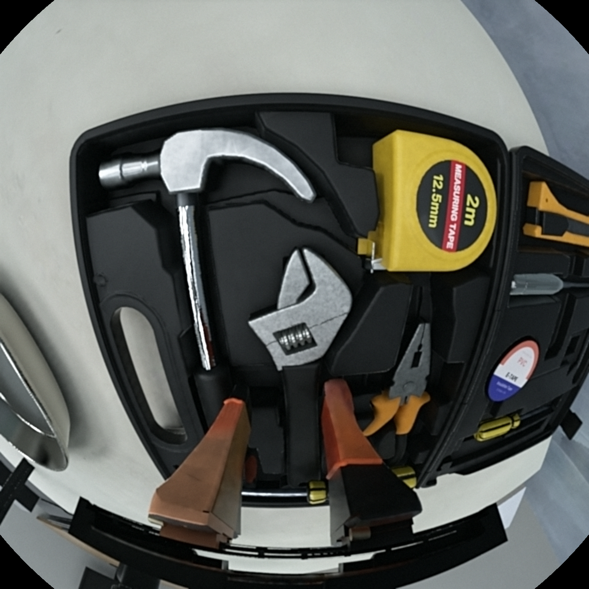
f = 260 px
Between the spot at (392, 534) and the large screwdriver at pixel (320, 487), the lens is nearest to the spot at (392, 534).
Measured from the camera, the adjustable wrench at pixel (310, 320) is 11.3 centimeters away.
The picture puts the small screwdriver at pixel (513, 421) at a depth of 16.2 centimeters.
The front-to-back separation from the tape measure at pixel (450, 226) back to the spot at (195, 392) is 3.8 centimeters.
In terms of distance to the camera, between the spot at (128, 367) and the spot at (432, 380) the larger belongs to the spot at (432, 380).
